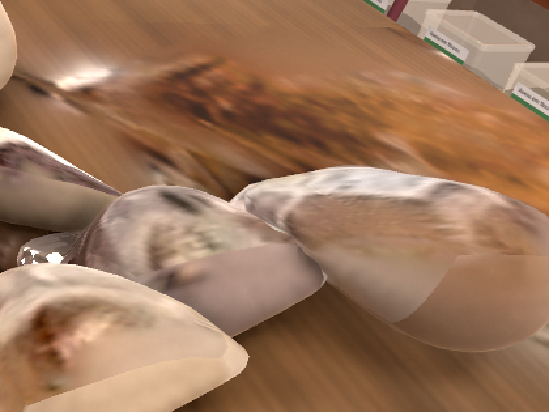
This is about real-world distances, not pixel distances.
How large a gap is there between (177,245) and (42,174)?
6.7 centimetres

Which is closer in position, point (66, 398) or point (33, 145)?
point (66, 398)

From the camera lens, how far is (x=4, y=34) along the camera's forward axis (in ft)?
1.028

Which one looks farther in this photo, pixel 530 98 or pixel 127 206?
pixel 530 98

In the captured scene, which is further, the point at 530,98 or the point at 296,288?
the point at 530,98

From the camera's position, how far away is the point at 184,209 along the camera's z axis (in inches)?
9.63

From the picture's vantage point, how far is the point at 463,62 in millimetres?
1758

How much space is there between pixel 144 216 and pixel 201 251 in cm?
2.2

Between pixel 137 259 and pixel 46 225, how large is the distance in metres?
0.063

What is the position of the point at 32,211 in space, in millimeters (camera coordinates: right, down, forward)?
(-87, 2, 272)

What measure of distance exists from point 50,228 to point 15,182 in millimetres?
24

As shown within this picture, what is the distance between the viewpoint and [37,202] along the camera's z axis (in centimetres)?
27.1

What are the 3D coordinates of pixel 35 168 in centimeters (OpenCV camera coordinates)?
(-8.5, -1.4, 27.0)

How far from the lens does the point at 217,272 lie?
23.6 cm

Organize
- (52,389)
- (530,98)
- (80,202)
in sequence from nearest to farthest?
(52,389)
(80,202)
(530,98)

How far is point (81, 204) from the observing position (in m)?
0.277

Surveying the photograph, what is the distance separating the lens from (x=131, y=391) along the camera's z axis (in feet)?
0.652

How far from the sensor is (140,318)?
208 millimetres

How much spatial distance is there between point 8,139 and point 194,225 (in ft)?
0.274

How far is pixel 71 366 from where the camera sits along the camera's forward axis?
19.1 centimetres

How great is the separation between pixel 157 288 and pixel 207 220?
2.8 cm

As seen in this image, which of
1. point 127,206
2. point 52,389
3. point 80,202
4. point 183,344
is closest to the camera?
point 52,389

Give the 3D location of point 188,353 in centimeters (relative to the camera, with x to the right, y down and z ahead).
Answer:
(-2.4, 4.1, 21.1)
